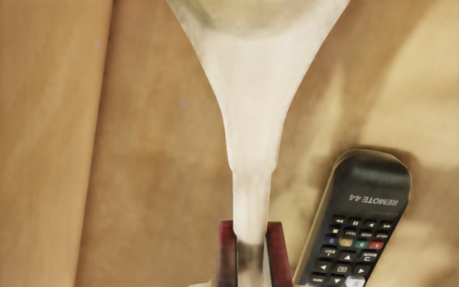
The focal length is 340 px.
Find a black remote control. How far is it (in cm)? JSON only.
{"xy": [358, 197], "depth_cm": 17.5}
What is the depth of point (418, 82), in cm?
17.2
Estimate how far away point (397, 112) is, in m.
0.179
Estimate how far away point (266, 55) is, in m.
0.080
